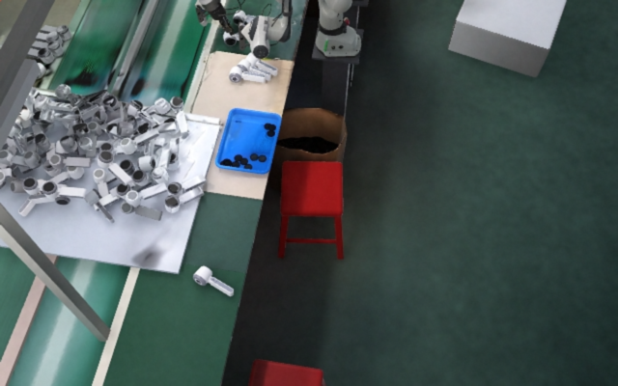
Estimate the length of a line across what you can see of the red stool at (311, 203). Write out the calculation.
Physical size ≈ 43.2 cm
Edges: (311, 242), (312, 161)
Size in the image = √((312 - 311)² + (242 - 161)²) = 81 px
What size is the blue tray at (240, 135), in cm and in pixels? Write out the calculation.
Physical size ≈ 24.4 cm
Edges: (223, 134), (275, 147)
Size in the image = √((275 - 223)² + (147 - 134)²) = 54 px
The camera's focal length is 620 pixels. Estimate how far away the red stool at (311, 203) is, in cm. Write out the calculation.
Distance = focal length × physical size / size in the image = 620 × 43.2 / 81 = 330.7 cm
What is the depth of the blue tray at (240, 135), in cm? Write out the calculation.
Distance = focal length × physical size / size in the image = 620 × 24.4 / 54 = 280.1 cm
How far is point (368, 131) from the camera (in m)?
3.768
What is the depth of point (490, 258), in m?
3.352
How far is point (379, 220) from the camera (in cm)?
346.4
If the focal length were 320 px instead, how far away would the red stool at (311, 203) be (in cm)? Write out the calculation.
Distance = focal length × physical size / size in the image = 320 × 43.2 / 81 = 170.7 cm
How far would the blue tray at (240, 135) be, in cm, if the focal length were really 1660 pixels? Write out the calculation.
Distance = focal length × physical size / size in the image = 1660 × 24.4 / 54 = 750.1 cm
